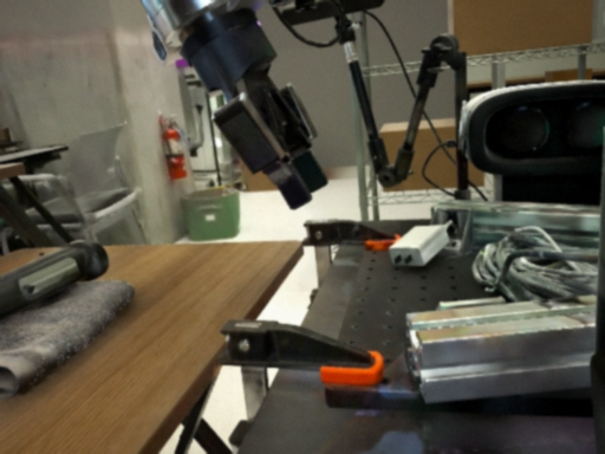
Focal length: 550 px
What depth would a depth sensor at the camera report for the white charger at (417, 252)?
50.5 cm
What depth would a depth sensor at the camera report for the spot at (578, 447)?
28.3 cm
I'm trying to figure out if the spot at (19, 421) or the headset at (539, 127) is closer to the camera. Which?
The spot at (19, 421)
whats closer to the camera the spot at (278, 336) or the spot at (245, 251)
The spot at (278, 336)
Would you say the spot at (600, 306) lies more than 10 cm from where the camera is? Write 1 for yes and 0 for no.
1
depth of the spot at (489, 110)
54.7 cm
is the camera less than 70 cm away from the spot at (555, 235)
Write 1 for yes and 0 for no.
1
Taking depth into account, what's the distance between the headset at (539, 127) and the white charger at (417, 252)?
20.6 cm
